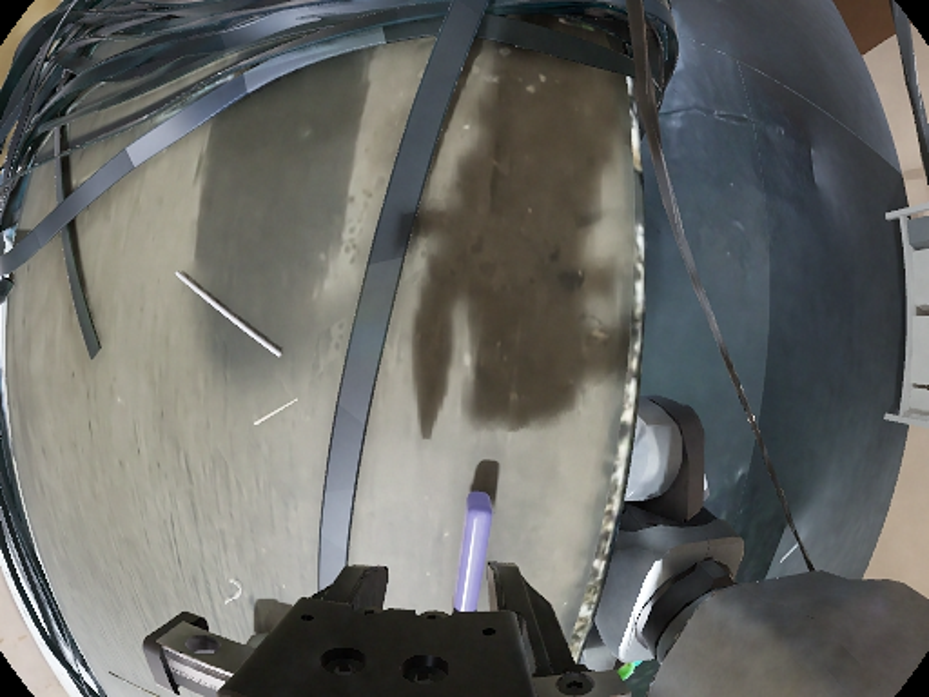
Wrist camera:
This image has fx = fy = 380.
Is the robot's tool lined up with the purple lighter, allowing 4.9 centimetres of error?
Yes
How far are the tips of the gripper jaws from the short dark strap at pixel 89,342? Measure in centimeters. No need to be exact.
25
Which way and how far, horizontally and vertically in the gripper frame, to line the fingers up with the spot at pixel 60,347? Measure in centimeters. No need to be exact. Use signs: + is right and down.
[-28, -9]
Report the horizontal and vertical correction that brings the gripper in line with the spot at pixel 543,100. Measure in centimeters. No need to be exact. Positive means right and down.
[+5, -21]
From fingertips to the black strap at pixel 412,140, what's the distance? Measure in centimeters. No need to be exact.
18
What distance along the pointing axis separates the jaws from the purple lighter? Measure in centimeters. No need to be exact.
3
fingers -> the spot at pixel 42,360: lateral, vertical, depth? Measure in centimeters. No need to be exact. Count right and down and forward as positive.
[-32, -8, +3]
